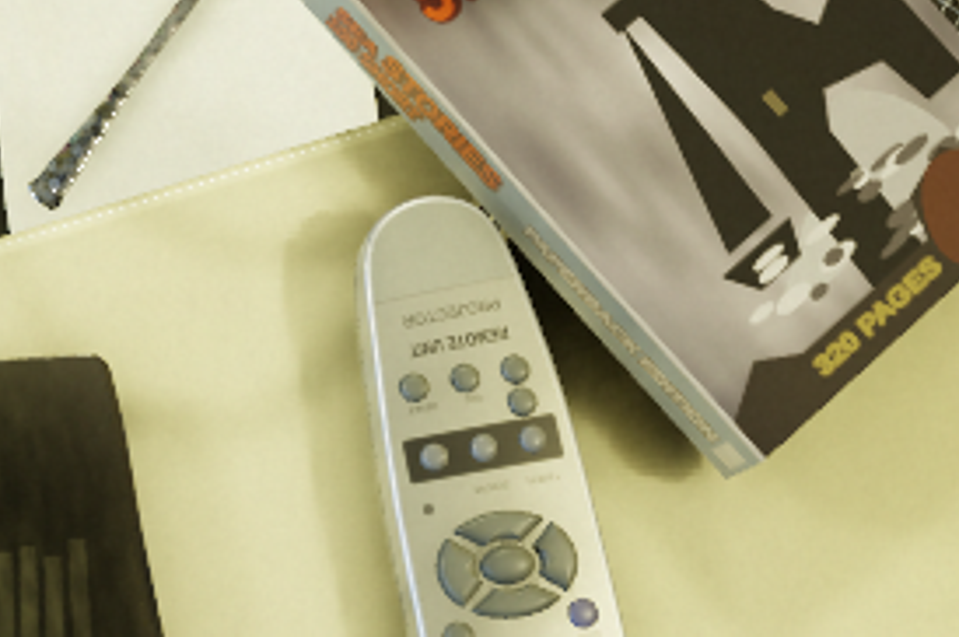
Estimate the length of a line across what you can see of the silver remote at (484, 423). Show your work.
Actual size ≈ 4.6 cm
Endpoints: (371, 448), (566, 406)
Apparent size = √((566 − 371)² + (448 − 406)²) = 199 px
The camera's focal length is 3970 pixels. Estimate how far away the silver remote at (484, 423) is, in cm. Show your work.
Distance from the camera = focal length × actual size / apparent size = 3970 × 4.6 / 199 = 91.8 cm
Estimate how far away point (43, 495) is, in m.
0.901
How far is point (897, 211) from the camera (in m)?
0.919
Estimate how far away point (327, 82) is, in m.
1.731
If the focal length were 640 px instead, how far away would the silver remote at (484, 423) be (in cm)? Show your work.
Distance from the camera = focal length × actual size / apparent size = 640 × 4.6 / 199 = 14.8 cm
